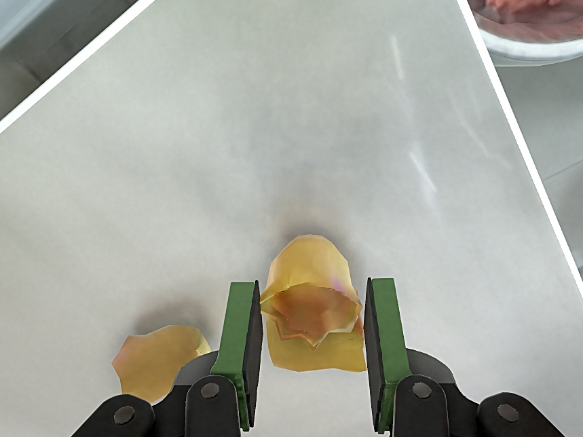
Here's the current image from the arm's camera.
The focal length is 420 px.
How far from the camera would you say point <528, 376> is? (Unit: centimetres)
20.6

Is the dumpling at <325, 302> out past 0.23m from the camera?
no

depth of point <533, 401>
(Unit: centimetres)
21.5

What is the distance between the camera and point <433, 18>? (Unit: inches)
5.1

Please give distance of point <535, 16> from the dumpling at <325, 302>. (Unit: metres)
0.385

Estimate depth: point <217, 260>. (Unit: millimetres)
175

